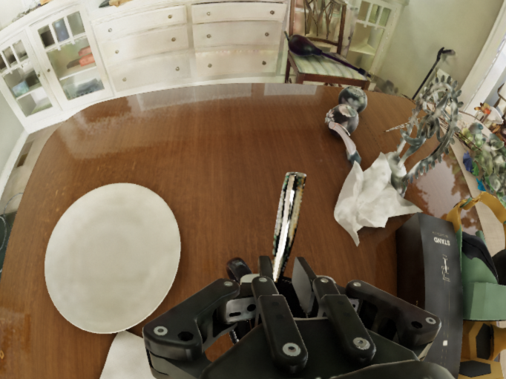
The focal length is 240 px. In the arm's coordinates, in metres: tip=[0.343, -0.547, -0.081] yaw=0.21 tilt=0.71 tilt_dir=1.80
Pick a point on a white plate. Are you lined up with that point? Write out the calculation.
White plate: at (119, 259)
Where the gripper would land, going straight down: (276, 274)
Error right in the image ≈ -0.190 m
Error up in the image ≈ 0.028 m
Image right, in the arm's axes = (cos(yaw), sin(yaw)) = (cos(0.21), sin(0.21)) = (0.978, 0.208)
Image up, in the arm's axes = (-sin(yaw), cos(yaw)) = (-0.208, 0.978)
Move = error right × image right + error up × image up = -0.190 × (0.978, 0.208) + 0.028 × (-0.208, 0.978) = (-0.192, -0.012) m
Target = tip + move = (0.343, -0.547) + (-0.192, -0.012) = (0.151, -0.559) m
Distance to move = √((-0.192)² + (-0.012)²) = 0.192 m
Lined up (within 0.02 m)? 0.192 ≥ 0.02, so no
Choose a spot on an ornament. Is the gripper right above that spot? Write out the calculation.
Ornament: at (398, 167)
Where the gripper would land, going straight down: (276, 274)
Error right in the image ≈ 0.249 m
Error up in the image ≈ 0.214 m
Image right, in the arm's axes = (cos(yaw), sin(yaw)) = (cos(0.21), sin(0.21)) = (0.978, 0.208)
Image up, in the arm's axes = (-sin(yaw), cos(yaw)) = (-0.208, 0.978)
Move = error right × image right + error up × image up = 0.249 × (0.978, 0.208) + 0.214 × (-0.208, 0.978) = (0.199, 0.261) m
Target = tip + move = (0.343, -0.547) + (0.199, 0.261) = (0.542, -0.286) m
Distance to move = √(0.199² + 0.261²) = 0.328 m
Lined up (within 0.02 m)? 0.328 ≥ 0.02, so no
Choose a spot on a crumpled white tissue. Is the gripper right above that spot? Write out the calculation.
Crumpled white tissue: at (360, 205)
Where the gripper would land, going straight down: (276, 274)
Error right in the image ≈ 0.149 m
Error up in the image ≈ 0.131 m
Image right, in the arm's axes = (cos(yaw), sin(yaw)) = (cos(0.21), sin(0.21)) = (0.978, 0.208)
Image up, in the arm's axes = (-sin(yaw), cos(yaw)) = (-0.208, 0.978)
Move = error right × image right + error up × image up = 0.149 × (0.978, 0.208) + 0.131 × (-0.208, 0.978) = (0.118, 0.159) m
Target = tip + move = (0.343, -0.547) + (0.118, 0.159) = (0.461, -0.388) m
Distance to move = √(0.118² + 0.159²) = 0.198 m
Lined up (within 0.02 m)? 0.198 ≥ 0.02, so no
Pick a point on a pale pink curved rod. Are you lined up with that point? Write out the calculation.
Pale pink curved rod: at (348, 142)
Where the gripper would land, going straight down: (276, 274)
Error right in the image ≈ 0.156 m
Error up in the image ≈ 0.260 m
Image right, in the arm's axes = (cos(yaw), sin(yaw)) = (cos(0.21), sin(0.21)) = (0.978, 0.208)
Image up, in the arm's axes = (-sin(yaw), cos(yaw)) = (-0.208, 0.978)
Move = error right × image right + error up × image up = 0.156 × (0.978, 0.208) + 0.260 × (-0.208, 0.978) = (0.098, 0.287) m
Target = tip + move = (0.343, -0.547) + (0.098, 0.287) = (0.441, -0.260) m
Distance to move = √(0.098² + 0.287²) = 0.303 m
Lined up (within 0.02 m)? 0.303 ≥ 0.02, so no
